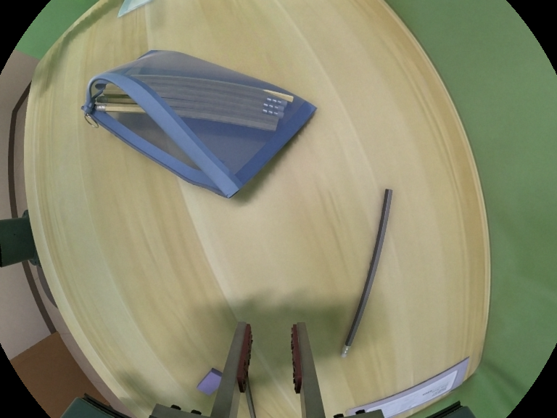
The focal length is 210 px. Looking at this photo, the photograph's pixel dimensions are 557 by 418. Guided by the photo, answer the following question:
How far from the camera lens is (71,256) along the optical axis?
0.660 feet

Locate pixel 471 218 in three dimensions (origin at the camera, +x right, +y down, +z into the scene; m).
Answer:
(0.238, 0.011, 0.186)

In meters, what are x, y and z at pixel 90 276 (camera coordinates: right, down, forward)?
(-0.259, 0.093, 0.201)

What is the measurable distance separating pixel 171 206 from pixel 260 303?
130 millimetres

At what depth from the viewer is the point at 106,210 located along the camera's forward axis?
0.641 ft

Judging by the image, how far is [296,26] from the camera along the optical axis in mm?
179

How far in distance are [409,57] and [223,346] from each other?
0.41 metres

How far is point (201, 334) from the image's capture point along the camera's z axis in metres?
0.20

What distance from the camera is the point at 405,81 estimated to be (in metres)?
0.18

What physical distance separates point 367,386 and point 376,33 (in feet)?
1.50

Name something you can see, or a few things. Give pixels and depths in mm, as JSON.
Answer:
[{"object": "purple eraser", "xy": [208, 386], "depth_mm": 196}, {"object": "wooden pencil", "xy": [129, 99], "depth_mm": 144}, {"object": "blue mesh pen pouch", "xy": [210, 141], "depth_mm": 128}, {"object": "dark grey pencil", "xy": [378, 243], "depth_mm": 184}]

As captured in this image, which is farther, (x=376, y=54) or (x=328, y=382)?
(x=328, y=382)

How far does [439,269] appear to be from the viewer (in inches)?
7.50

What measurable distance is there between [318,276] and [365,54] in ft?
0.80

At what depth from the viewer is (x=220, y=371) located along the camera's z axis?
0.20m

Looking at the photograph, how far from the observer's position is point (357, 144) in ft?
0.61

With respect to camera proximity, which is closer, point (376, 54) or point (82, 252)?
point (376, 54)

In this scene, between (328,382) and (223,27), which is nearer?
(223,27)
